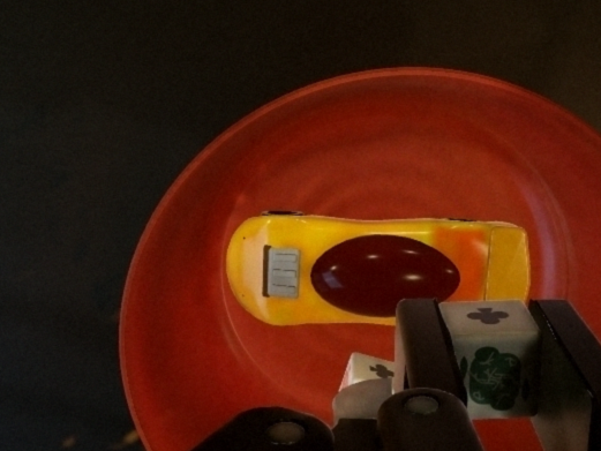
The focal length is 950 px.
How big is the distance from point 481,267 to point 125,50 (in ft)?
0.328

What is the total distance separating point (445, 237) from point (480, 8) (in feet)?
0.180

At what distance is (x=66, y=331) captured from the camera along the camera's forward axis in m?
0.252

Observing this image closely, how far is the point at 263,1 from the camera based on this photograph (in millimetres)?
224

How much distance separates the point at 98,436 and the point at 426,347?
0.142 metres

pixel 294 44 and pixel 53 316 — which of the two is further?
pixel 53 316

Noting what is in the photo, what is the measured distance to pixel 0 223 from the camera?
0.243 metres

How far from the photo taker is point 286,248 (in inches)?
8.95

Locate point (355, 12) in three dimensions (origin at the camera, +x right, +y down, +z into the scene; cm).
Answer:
(1.3, -5.1, 22.5)

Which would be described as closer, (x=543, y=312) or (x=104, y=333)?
(x=543, y=312)

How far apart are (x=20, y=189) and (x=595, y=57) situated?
14.5 cm

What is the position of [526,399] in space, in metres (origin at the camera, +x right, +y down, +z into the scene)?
(0.038, 0.029, 0.160)

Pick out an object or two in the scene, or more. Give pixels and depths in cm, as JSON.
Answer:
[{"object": "small toy car", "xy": [441, 265], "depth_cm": 22.5}]

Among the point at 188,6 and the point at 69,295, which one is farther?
the point at 69,295

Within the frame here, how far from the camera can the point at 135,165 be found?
0.237 m

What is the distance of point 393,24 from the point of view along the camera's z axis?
0.740 feet

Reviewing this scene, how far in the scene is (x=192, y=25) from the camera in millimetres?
226

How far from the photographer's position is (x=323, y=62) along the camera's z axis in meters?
0.229
